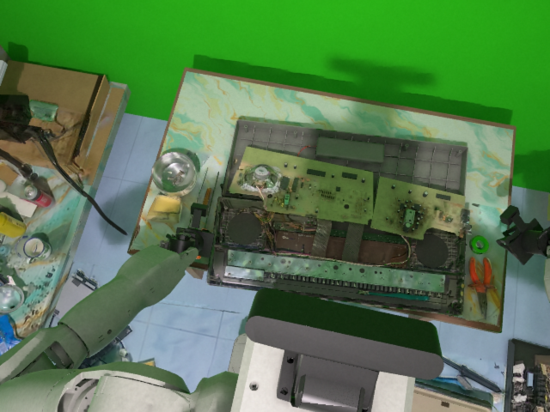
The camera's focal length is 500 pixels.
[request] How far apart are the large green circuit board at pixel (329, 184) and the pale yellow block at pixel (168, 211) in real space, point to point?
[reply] 0.46 meters
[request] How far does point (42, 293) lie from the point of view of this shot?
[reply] 1.93 meters
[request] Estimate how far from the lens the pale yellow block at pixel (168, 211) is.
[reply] 1.43 meters
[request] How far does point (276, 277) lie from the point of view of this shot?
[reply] 1.39 meters
